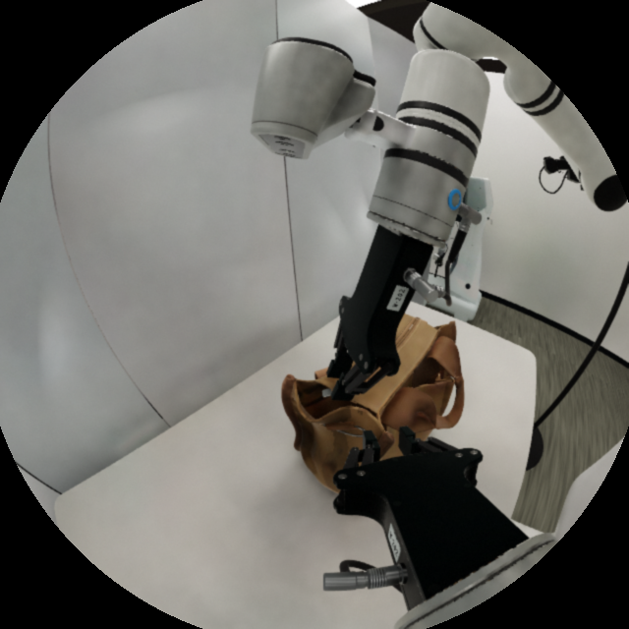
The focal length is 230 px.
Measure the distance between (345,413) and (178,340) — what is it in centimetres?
32.8

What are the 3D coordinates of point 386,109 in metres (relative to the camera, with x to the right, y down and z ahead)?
(0.233, -0.661, 0.507)

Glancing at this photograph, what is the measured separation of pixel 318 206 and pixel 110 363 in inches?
20.96

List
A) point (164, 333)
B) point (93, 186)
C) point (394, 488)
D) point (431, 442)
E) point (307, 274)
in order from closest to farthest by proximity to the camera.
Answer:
point (394, 488), point (431, 442), point (93, 186), point (164, 333), point (307, 274)

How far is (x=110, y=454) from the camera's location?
29.3 centimetres

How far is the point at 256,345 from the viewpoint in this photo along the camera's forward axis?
0.510 meters

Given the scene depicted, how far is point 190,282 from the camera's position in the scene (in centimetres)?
34.9

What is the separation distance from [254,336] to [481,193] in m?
1.813

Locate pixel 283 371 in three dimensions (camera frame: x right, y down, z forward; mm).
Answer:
(-70, 127, 505)

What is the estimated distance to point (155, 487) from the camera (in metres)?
0.253

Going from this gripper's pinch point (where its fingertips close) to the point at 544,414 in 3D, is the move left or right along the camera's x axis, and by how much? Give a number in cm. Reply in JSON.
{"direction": "right", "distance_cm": 110.1}

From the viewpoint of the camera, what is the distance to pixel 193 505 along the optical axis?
0.242 meters

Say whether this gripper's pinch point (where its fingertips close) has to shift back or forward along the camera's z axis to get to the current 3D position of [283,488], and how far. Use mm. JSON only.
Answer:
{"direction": "forward", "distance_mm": 120}

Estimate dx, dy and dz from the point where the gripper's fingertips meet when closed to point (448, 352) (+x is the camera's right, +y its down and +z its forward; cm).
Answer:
(12.6, -5.0, 11.2)

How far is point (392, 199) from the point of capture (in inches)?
4.39

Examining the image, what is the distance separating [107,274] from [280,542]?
46.1 centimetres

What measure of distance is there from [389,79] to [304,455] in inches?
40.90

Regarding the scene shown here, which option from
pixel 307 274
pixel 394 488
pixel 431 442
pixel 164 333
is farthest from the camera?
pixel 307 274

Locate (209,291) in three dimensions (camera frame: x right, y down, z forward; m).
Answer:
(-0.188, -0.042, 0.383)

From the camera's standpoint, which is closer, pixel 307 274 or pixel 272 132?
pixel 272 132

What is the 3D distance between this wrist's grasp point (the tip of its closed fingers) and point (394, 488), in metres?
0.087

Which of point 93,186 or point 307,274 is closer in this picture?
point 93,186

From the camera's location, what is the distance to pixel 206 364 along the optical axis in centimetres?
43.1

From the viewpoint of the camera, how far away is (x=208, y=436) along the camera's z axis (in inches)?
14.16

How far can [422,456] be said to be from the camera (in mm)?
108

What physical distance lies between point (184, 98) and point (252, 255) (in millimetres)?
319

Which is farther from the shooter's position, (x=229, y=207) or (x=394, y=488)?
(x=229, y=207)
